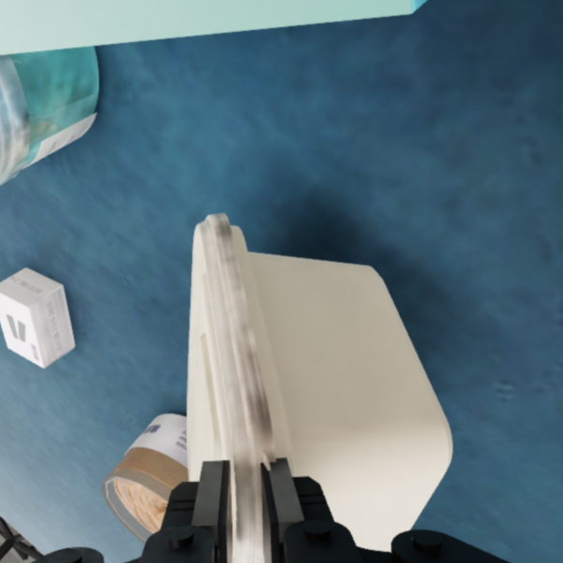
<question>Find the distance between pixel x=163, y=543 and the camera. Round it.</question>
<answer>Looks like 0.10 m.</answer>
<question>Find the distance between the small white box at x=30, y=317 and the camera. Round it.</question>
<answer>Looks like 0.37 m.</answer>
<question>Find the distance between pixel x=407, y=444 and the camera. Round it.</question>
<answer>Looks like 0.17 m.</answer>
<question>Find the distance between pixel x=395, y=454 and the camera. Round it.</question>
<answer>Looks like 0.17 m.</answer>
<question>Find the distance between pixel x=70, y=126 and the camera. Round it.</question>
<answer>Looks like 0.26 m.</answer>
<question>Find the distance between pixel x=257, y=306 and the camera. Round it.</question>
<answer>Looks like 0.18 m.</answer>
